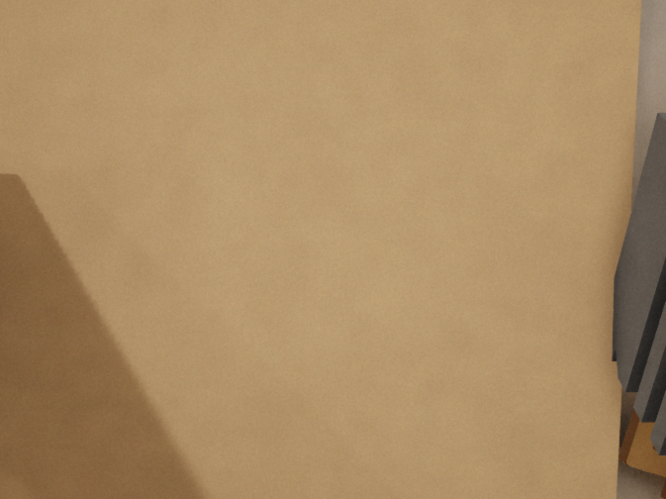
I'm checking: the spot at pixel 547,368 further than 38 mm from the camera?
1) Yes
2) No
1

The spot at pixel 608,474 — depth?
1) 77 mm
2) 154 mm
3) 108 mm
1

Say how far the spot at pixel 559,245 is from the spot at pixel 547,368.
12 mm.

